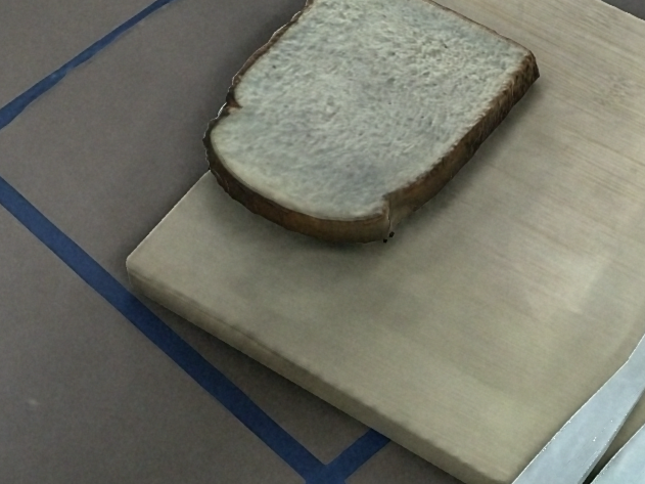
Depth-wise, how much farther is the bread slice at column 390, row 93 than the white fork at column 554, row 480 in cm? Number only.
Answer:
10.8
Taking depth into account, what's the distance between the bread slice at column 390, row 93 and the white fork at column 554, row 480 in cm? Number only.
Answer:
19.7
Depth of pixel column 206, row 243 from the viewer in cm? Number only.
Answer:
79.8
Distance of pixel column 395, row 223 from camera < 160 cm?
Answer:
Yes
